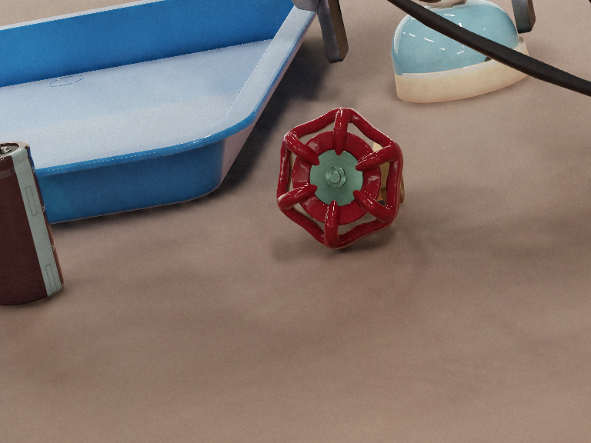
Question: What's the camera depth reading for the brass valve at column 347, row 173?
Answer: 99.6 cm

Question: quick q: point column 88, row 248 under 60 cm from the cam?
Answer: no

Question: Is point column 250, row 51 less than 240 cm from the camera?
Answer: yes

Question: Can you tell how far point column 288, row 226 is from the camera?
Answer: 105.2 cm

Question: Need depth of point column 429, row 407 from the camera.
Answer: 82.3 cm

Question: Is the gap between the camera and point column 456, row 268 smaller than 40 cm?
Answer: no

Question: Tell me the distance from the viewpoint to point column 413, row 181.
Answer: 107.5 cm

Question: What's the range from the camera to point column 330, row 134?
Answer: 99.6 cm

